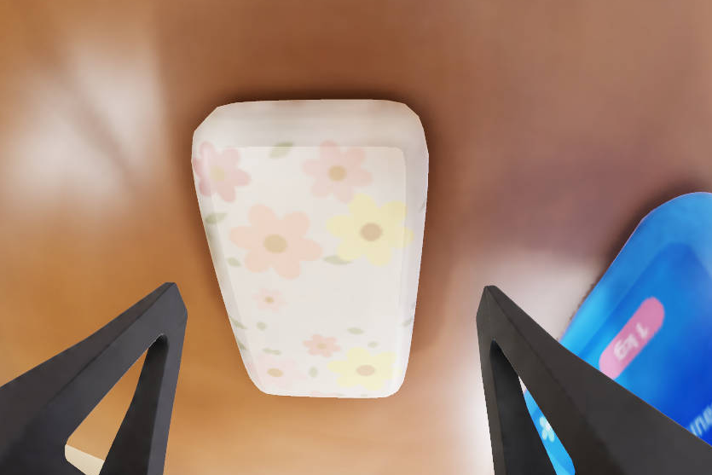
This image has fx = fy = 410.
Teleop check — nudging the hand 37 millimetres forward, would it still be short of the spot at (363, 101)?
[A] Yes
[B] No

B

Please estimate the fingertips' distance from the spot at (268, 108).
[A] 54 millimetres
[B] 25 millimetres

A

so is the spot at (250, 127) left of the tool tip or what
[A] Yes
[B] No

A

Gripper aimed at the spot at (363, 101), within 20 millimetres?
[A] No
[B] Yes

A

